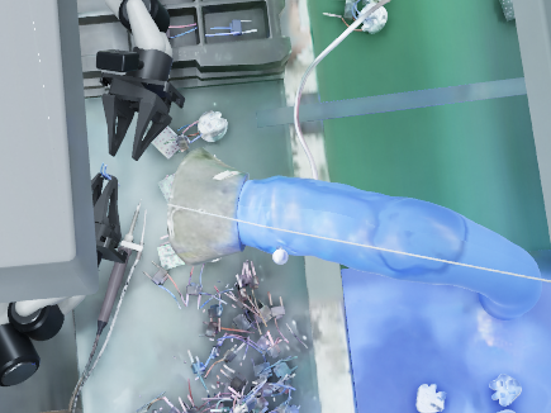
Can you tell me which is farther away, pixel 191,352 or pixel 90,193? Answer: My answer is pixel 191,352.
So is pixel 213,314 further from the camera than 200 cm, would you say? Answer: no
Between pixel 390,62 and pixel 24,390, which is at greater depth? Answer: That would be pixel 24,390.
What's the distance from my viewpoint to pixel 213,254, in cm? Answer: Its depth is about 144 cm.
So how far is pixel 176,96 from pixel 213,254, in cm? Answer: 23 cm or so.
